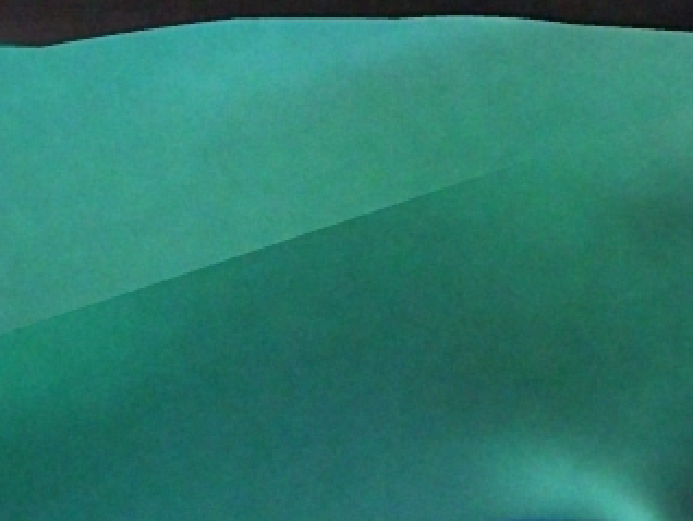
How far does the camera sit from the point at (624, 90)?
That's 28.8 cm.
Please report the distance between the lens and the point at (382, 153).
It's roughly 28.0 cm from the lens.
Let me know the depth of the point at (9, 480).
Its depth is about 22.1 cm.
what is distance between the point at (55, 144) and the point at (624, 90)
~22.1 cm
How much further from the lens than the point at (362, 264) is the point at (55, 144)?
The gap is 4.6 cm.
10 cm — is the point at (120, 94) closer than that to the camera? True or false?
false
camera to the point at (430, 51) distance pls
31.1 cm.
